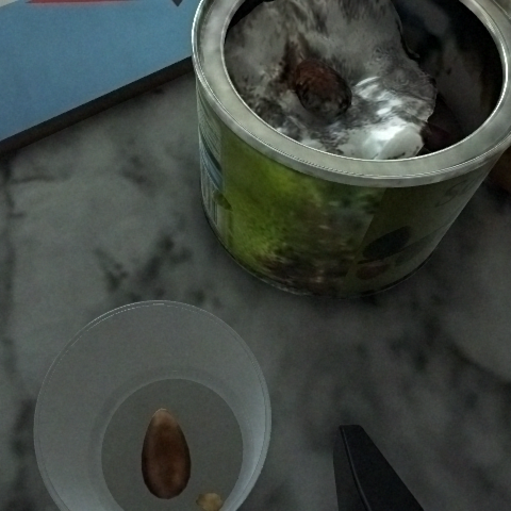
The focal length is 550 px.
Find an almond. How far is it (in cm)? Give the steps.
Location: (166, 468)
Opposite edges: (166, 410), (166, 499)
Size in pixels = 499 - 410 = 89 px
True size ≈ 2.2 cm
Distance = focal length * true size / size in pixels = 550 * 2.2 / 89 = 13.6 cm
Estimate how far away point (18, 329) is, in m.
0.166
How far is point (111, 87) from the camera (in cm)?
20.1
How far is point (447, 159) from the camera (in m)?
0.121
